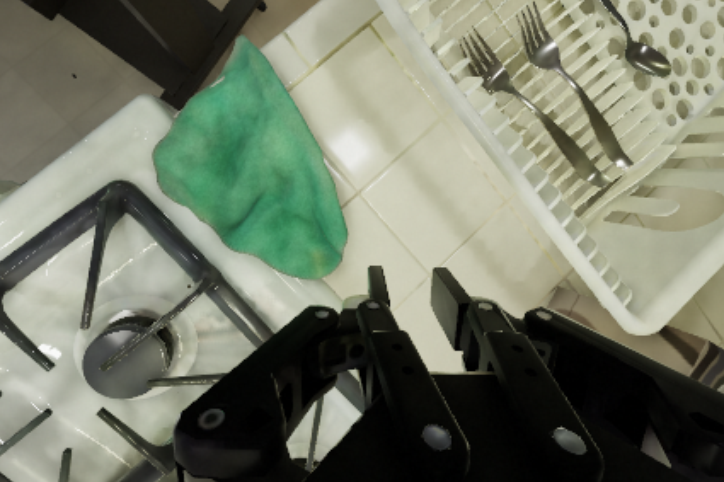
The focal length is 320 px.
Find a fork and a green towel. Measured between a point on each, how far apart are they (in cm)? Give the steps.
Fork: at (609, 145), depth: about 31.5 cm
Green towel: at (259, 203), depth: about 27.2 cm
Difference across the image: about 33.4 cm
Depth difference = 31.5 - 27.2 = 4.3 cm
Distance = sqrt(difference across the image^2 + depth difference^2) = sqrt(33.4^2 + 4.3^2) = 33.7 cm
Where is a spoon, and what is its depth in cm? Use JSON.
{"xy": [636, 51], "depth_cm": 33.1}
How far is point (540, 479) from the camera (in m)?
0.06
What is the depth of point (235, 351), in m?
0.33
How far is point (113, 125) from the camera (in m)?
0.27
